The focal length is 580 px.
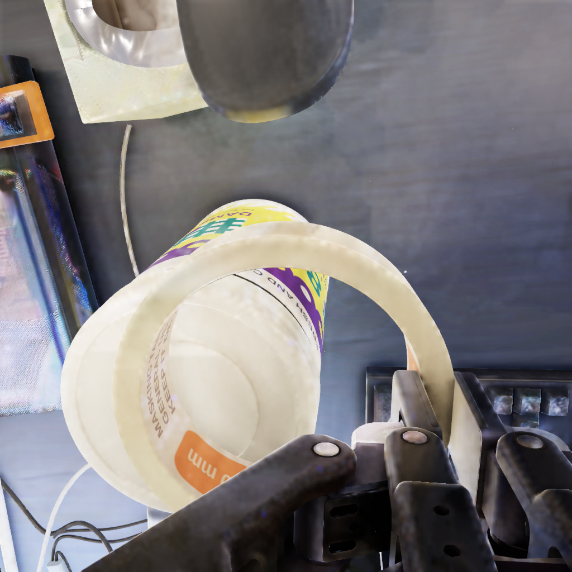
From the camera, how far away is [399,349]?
0.443 m

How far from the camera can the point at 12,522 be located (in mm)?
528

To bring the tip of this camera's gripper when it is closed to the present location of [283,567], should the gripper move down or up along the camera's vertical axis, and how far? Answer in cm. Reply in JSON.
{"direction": "down", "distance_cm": 2.2}

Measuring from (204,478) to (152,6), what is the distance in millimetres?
277

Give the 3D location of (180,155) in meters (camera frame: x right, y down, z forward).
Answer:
(-0.075, -0.092, 0.414)

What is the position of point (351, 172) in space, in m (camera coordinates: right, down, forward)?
(0.046, -0.079, 0.407)

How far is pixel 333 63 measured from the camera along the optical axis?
0.230m

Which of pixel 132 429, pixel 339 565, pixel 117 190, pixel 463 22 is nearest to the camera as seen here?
pixel 339 565

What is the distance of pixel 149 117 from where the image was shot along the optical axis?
1.176 feet

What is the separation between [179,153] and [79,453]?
0.888 feet

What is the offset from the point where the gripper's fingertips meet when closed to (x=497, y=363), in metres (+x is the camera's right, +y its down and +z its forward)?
(0.118, 0.025, 0.275)

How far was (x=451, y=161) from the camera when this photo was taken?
15.69 inches

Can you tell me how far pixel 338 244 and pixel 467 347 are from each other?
1.041ft

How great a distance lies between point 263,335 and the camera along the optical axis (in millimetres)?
225

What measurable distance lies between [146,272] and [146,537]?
0.185 meters

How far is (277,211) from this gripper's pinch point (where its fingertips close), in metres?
0.244

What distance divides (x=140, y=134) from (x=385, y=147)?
171 millimetres

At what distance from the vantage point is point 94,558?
0.531m

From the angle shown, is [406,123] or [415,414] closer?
[415,414]

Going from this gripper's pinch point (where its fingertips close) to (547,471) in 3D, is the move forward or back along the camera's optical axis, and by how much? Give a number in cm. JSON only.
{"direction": "back", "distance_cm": 5.7}

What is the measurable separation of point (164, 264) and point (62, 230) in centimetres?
16.9

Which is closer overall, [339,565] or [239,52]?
[339,565]

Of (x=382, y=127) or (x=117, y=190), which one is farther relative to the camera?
(x=117, y=190)

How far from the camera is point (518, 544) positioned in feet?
0.385

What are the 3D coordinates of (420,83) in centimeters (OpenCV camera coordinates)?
(8.9, -13.3, 38.5)

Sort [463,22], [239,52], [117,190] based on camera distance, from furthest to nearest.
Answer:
[117,190], [463,22], [239,52]

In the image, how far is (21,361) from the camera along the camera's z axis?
418 millimetres
